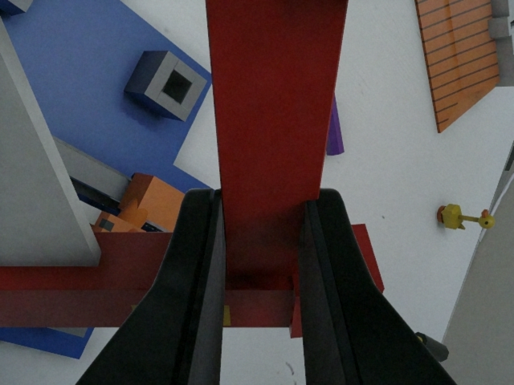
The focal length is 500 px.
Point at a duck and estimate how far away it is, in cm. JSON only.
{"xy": [450, 217], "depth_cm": 52.0}
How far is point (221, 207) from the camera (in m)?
0.094
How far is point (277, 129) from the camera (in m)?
0.080
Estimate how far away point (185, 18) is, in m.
0.311
